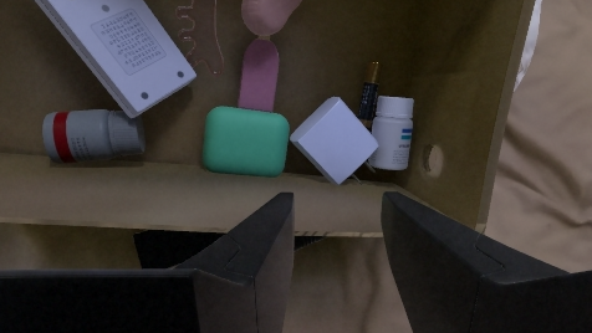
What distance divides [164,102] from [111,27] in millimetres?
53

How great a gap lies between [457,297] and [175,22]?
223mm

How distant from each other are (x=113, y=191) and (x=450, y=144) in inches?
7.18

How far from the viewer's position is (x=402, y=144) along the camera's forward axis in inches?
9.65

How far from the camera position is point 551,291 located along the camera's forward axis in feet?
0.143

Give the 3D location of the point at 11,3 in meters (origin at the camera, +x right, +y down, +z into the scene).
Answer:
(-0.163, -0.094, 0.214)

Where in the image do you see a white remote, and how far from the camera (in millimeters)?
(139, 47), 207 millimeters

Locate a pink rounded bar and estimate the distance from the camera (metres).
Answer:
(260,100), 0.239 metres

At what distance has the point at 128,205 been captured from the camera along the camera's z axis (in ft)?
0.561

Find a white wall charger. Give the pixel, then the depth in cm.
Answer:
(347, 141), 23.8 cm

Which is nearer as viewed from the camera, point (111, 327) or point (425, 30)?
point (111, 327)

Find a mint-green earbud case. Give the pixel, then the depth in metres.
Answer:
[233, 134], 0.230 metres

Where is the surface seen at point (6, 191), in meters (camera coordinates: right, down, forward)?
(-0.130, 0.011, 0.169)

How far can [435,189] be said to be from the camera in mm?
223

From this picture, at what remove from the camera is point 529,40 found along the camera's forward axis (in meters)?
0.296

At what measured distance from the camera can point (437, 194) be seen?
0.222m

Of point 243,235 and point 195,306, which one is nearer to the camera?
point 195,306

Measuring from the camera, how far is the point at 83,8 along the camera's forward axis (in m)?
0.192

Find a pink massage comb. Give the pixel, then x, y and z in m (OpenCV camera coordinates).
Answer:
(213,62), at (-0.051, -0.064, 0.230)

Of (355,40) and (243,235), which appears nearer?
(243,235)

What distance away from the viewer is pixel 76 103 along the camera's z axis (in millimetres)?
230

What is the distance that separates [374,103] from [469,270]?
0.205m
